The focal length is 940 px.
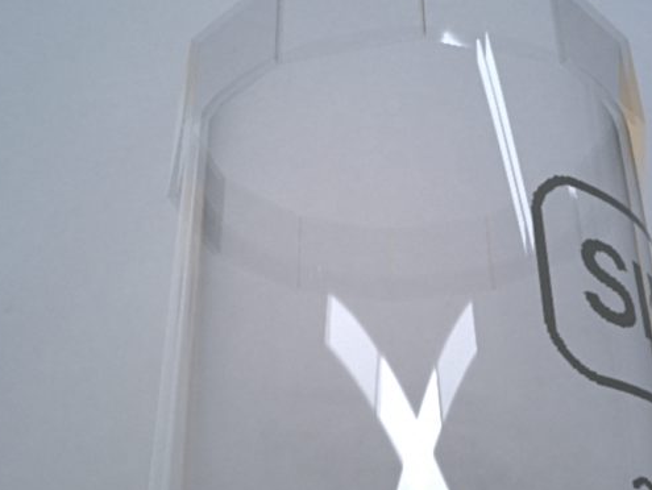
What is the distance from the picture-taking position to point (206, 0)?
0.753 ft

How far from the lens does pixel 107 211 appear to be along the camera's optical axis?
197mm

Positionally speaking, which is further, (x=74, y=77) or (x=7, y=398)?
(x=74, y=77)

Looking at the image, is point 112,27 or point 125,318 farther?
point 112,27

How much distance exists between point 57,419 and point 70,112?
0.241 ft

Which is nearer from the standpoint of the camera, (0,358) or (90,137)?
(0,358)

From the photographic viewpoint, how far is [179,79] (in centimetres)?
21.6

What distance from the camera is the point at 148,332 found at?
182mm

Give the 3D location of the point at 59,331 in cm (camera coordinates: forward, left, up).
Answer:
(18.2, 5.2, -1.7)

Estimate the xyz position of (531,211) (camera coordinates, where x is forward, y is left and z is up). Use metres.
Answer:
(0.109, -0.024, 0.004)

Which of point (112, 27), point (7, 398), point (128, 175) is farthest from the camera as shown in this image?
point (112, 27)

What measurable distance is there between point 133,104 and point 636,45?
0.389 ft

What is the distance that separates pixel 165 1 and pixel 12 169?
5.8cm

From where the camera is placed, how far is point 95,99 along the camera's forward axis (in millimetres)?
213

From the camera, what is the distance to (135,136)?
0.680 ft

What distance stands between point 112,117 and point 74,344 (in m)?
0.056

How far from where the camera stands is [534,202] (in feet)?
0.361

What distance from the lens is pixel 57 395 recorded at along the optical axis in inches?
6.89

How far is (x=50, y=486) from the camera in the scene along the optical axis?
0.166 meters

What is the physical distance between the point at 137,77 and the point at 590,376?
0.146 metres

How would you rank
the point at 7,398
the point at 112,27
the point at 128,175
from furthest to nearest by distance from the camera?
the point at 112,27 > the point at 128,175 > the point at 7,398

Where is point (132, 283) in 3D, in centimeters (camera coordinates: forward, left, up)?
(18.8, 3.9, -0.8)

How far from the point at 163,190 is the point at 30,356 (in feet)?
0.145
